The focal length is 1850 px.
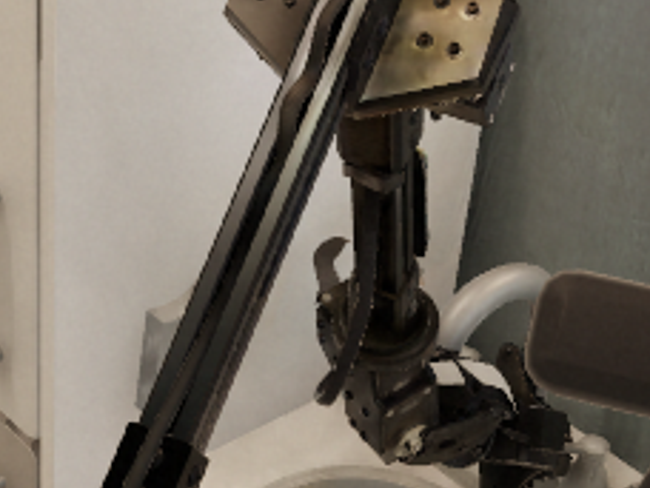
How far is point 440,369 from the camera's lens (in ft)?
3.00

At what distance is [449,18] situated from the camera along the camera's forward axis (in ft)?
2.18

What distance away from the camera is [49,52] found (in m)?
0.85

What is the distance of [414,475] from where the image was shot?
108.2 centimetres

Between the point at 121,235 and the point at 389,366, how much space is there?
0.599 ft

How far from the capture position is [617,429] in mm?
1109

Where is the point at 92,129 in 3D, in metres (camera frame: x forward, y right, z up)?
(0.888, -0.112, 0.055)

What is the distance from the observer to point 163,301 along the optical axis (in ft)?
3.24

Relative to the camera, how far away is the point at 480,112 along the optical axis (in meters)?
0.69

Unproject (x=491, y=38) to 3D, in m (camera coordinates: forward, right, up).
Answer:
(0.658, 0.059, 0.072)

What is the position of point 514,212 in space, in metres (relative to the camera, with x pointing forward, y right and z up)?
(1.116, 0.114, 0.019)

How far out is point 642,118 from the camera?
1.02m

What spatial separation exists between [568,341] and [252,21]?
0.33m

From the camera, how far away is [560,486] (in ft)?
3.42
